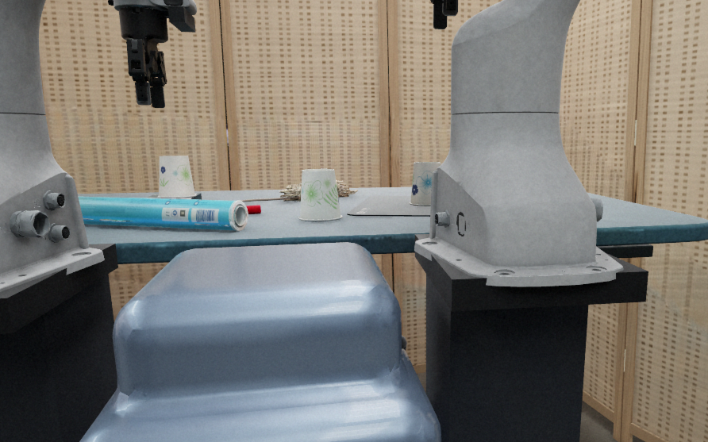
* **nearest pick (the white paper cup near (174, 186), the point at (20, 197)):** The point at (20, 197)
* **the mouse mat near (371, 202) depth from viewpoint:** 111.0 centimetres
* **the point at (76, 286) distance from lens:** 52.5 centimetres
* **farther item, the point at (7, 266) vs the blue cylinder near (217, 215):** The blue cylinder near (217, 215)
